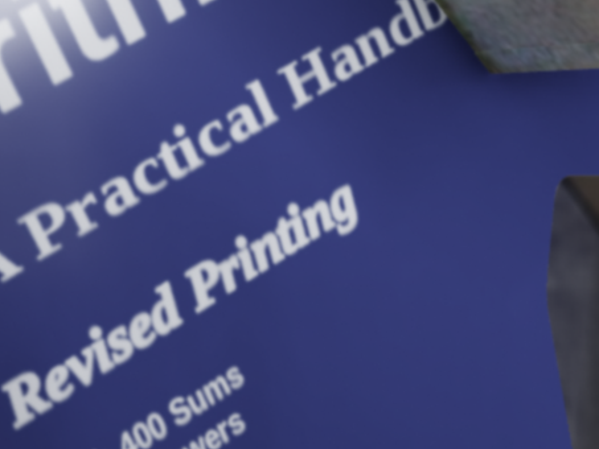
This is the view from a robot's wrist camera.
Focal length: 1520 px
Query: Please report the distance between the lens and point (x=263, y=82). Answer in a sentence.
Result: That's 23.1 cm.
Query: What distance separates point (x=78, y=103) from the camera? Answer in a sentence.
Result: I'd estimate 21.6 cm.
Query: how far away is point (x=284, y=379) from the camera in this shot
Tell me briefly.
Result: 23.7 cm from the camera.
